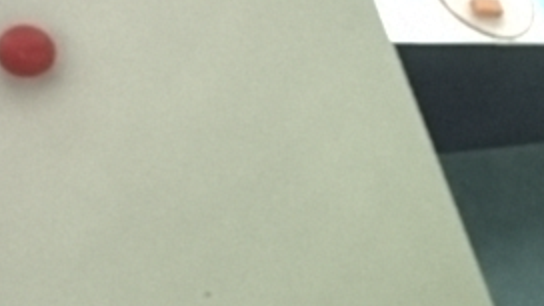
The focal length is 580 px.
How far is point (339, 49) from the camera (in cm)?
46.9
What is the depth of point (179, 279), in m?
0.331
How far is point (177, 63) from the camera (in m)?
0.401
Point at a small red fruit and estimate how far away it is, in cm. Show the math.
Position in the image: (31, 53)
Opposite edges: (26, 24), (26, 78)
Apparent size = 78 - 24 = 54 px
Physical size ≈ 3.1 cm
Distance from the camera = focal length * physical size / apparent size = 580 * 3.1 / 54 = 33.3 cm
